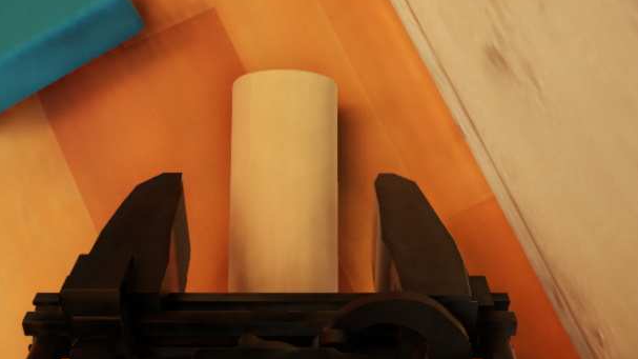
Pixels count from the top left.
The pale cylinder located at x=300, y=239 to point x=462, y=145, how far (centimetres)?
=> 6.4 centimetres.
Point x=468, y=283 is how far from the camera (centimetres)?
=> 14.6 centimetres.
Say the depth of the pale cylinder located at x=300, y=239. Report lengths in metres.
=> 0.189 metres.
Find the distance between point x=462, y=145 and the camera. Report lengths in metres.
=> 0.223 metres.
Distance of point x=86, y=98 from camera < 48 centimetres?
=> Yes.
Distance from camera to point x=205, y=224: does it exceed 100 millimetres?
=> Yes.
